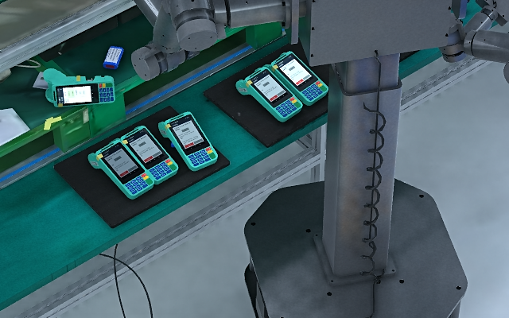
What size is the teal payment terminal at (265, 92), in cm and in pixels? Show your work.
Actual size ≈ 15.4 cm
Endpoints: (249, 75), (290, 117)
Apparent size = sqrt((290 - 249)^2 + (117 - 75)^2) = 59 px
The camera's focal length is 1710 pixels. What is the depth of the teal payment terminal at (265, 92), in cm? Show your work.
Depth = focal length * actual size / apparent size = 1710 * 15.4 / 59 = 446.3 cm
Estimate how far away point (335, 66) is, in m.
3.945
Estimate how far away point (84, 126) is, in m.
4.201
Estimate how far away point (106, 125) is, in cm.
424.9
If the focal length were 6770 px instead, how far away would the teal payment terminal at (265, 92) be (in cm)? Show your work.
Depth = focal length * actual size / apparent size = 6770 * 15.4 / 59 = 1767.1 cm
